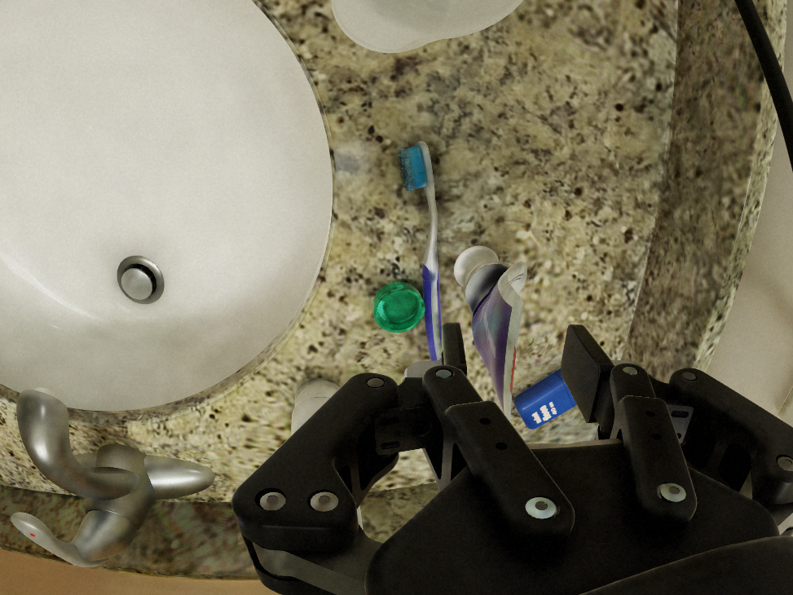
Report the horizontal and vertical correction that brings the gripper in line with the silver faucet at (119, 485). (Unit: mm) Answer in a sentence.
Answer:
For the TCP to aim directly at the silver faucet, the required in-plane correction is 263 millimeters to the left and 149 millimeters down.
Horizontal and vertical move so the jaws point at the surface at (552, 401) in mm? Answer in a sentence.
Answer:
The end effector points straight at the surface at (552, 401) after shifting 66 millimeters to the right and 114 millimeters down.
The gripper needs to line up with the surface at (141, 574); what side-to-side move does that take in mm? Answer in a sentence.
Answer:
The left-right offset of the surface at (141, 574) with respect to the end effector is 273 millimeters to the left.
Suppose you drive the end effector forward by 10 millimeters. Would you still come up short of the silver faucet?
Answer:
yes
Does the TCP fall short of the surface at (552, 401) after 50 millimeters along its heading?
Answer:
yes
